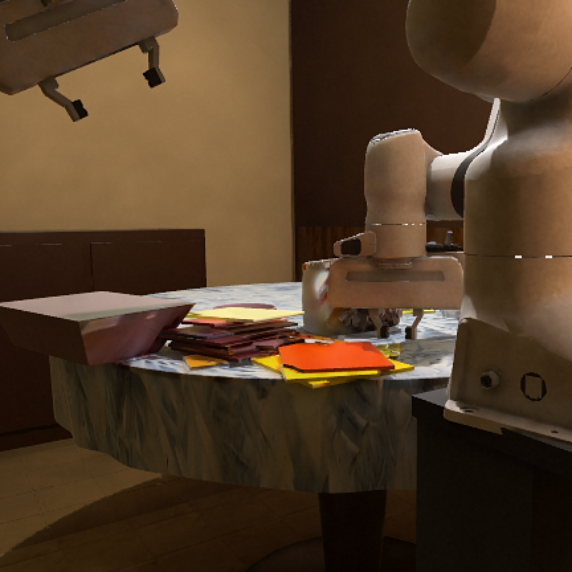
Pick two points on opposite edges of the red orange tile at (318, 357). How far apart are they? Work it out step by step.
True span ≈ 12.9 cm
Opposite edges: (280, 359), (383, 355)
Span in the image = √((383 - 280)² + (359 - 355)²) = 103 px
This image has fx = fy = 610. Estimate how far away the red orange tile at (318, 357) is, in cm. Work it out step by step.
Depth = focal length × true span / span in the image = 610 × 12.9 / 103 = 76.4 cm
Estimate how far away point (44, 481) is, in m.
2.058
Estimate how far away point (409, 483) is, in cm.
73.1
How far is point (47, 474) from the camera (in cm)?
211.1
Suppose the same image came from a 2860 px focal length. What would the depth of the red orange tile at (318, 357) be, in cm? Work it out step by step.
Depth = focal length × true span / span in the image = 2860 × 12.9 / 103 = 358.2 cm
